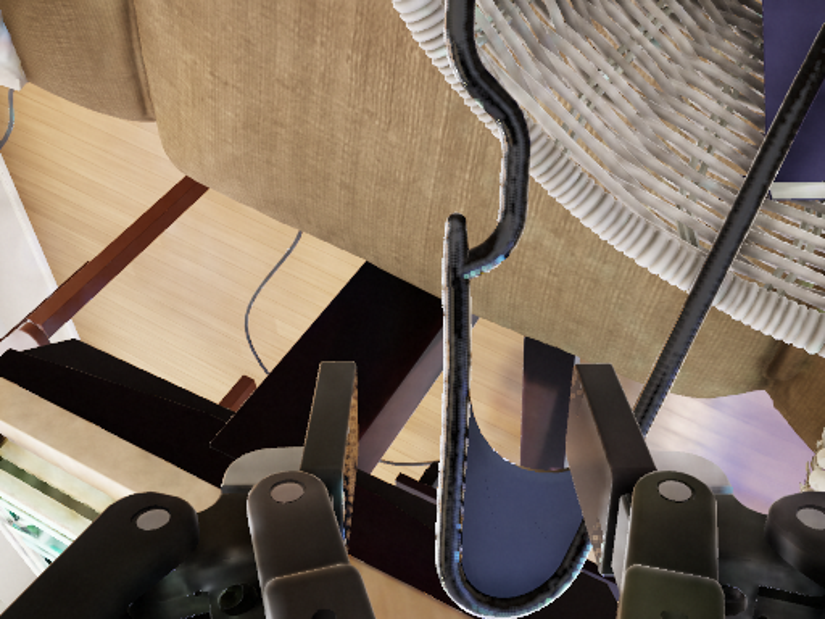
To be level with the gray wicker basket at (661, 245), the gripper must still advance 7.3 centimeters.
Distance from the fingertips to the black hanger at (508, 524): 6.9 centimeters.
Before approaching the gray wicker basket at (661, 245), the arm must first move 5.7 centimeters right and 0.5 centimeters up.
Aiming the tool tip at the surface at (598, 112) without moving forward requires 4.4 centimeters right and 3.3 centimeters up.
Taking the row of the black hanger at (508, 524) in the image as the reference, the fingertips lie above it.
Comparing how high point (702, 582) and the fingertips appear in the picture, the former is lower.
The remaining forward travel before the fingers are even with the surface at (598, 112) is 10.5 centimeters.
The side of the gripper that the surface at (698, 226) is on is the right.
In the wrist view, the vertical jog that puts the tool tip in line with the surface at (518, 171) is 3.3 centimeters up.
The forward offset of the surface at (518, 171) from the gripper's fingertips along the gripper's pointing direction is 4.7 centimeters.
